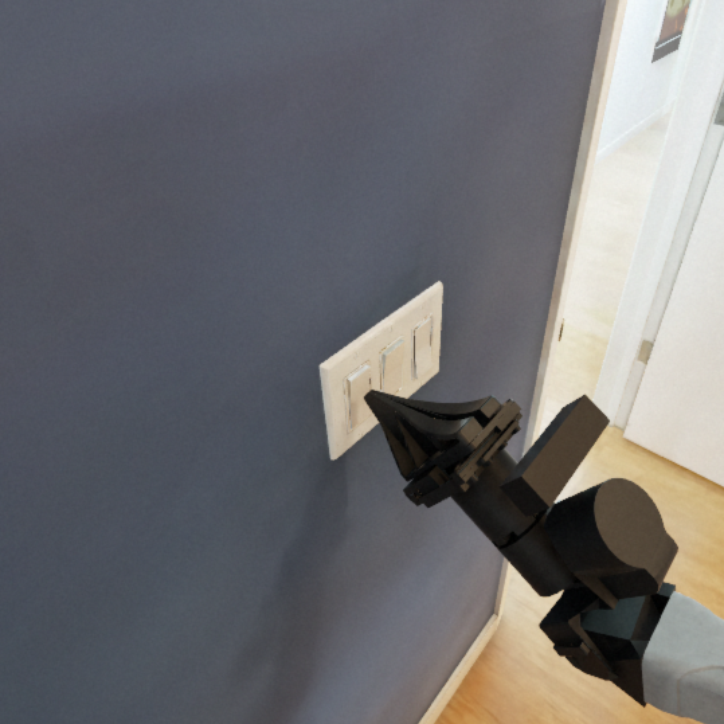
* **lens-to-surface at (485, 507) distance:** 42.2 cm
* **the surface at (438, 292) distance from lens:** 54.3 cm
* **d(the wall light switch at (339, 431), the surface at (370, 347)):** 8.2 cm
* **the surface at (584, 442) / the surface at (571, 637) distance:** 14.6 cm
